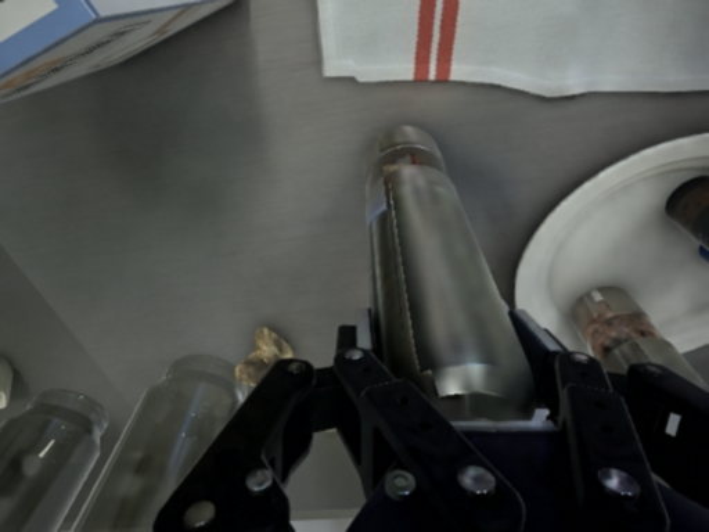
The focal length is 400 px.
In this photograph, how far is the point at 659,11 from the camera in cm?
24.1

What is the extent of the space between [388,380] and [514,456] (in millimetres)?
33

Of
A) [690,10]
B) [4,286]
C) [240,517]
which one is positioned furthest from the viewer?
[4,286]

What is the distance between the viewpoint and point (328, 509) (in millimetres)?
423

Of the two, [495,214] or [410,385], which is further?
[495,214]

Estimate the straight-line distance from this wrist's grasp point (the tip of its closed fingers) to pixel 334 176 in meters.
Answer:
0.178

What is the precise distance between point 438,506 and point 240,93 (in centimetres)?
27.8

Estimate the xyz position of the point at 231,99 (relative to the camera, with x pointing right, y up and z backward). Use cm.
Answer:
(-8.5, 11.5, -27.9)

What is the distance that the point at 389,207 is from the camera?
0.197 metres

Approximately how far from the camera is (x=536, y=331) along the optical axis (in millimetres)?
141

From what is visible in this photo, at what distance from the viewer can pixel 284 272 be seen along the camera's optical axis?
36.6cm

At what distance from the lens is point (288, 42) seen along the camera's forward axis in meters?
0.258

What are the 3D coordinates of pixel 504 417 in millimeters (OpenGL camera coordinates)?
(44, -44, -118)

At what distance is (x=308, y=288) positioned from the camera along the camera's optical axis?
14.84 inches

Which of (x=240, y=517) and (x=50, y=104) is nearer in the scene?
(x=240, y=517)

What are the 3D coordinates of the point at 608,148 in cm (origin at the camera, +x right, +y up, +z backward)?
(18.4, 8.5, -29.2)

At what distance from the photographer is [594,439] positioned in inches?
3.17

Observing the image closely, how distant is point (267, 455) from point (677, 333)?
0.437 m

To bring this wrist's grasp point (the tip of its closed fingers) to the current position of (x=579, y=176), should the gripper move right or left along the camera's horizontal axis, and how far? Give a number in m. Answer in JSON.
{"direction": "right", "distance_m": 0.137}

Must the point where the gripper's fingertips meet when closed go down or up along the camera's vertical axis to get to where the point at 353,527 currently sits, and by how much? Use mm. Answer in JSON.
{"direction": "down", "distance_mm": 21}

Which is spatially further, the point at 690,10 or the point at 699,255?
the point at 699,255

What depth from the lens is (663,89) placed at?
262 mm

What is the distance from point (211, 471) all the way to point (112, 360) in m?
0.445

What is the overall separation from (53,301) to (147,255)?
124 millimetres

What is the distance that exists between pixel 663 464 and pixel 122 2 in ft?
0.669

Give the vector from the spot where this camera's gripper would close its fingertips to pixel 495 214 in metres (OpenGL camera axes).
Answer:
(0.080, 0.067, -0.157)

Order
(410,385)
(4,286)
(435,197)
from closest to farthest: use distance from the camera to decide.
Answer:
(410,385)
(435,197)
(4,286)
